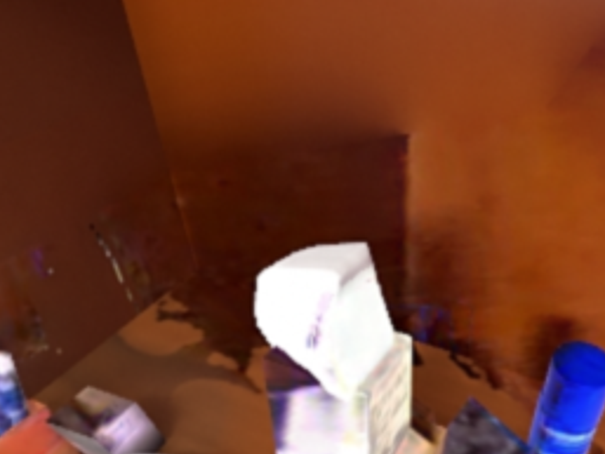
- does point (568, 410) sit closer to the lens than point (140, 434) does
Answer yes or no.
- Yes
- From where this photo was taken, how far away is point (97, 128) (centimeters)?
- 67.0 cm
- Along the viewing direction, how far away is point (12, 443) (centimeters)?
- 53.0 cm
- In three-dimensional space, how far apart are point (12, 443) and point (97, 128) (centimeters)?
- 30.7 cm
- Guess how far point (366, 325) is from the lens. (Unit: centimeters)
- 28.4 cm
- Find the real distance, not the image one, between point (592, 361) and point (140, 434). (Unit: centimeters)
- 41.3 cm
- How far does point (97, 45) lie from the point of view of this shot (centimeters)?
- 65.0 cm
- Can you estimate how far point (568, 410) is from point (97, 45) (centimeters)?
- 55.6 cm
